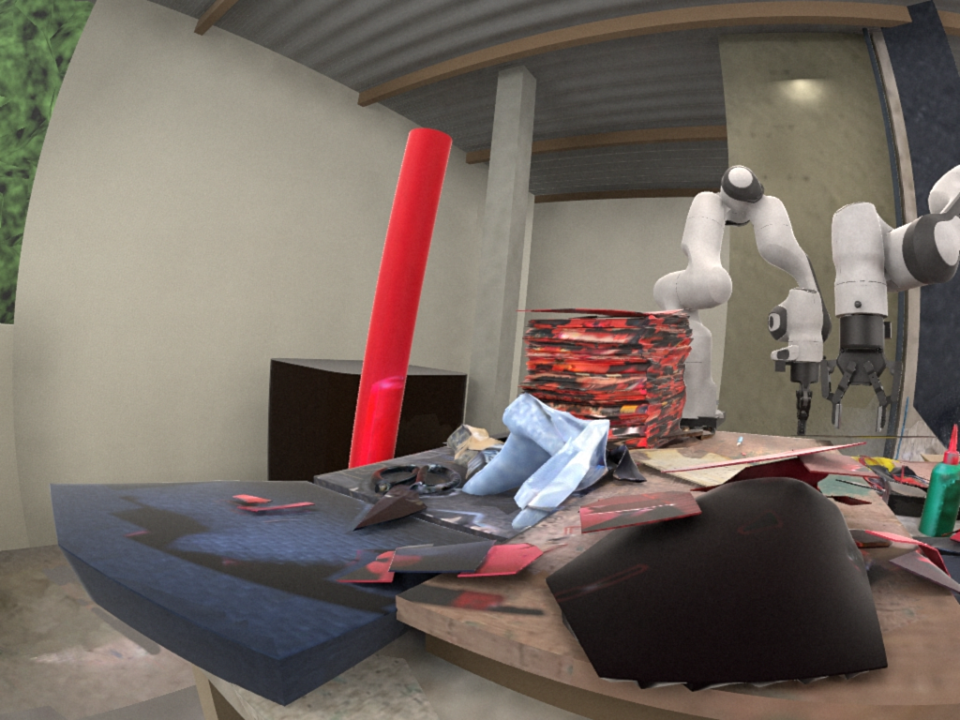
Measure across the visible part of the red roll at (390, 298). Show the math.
Real size ~ 7.7 cm
Opposite edges: (375, 295), (418, 304)
Size in the image = sqrt((418 - 375)**2 + (304 - 295)**2) = 44 px
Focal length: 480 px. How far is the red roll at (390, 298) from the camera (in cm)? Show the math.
Distance = focal length * real size / size in the image = 480 * 7.7 / 44 = 84.0 cm
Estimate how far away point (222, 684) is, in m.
0.218
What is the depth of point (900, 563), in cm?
20.2
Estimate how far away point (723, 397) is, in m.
1.574
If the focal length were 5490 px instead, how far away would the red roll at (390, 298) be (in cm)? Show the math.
Distance = focal length * real size / size in the image = 5490 * 7.7 / 44 = 960.8 cm
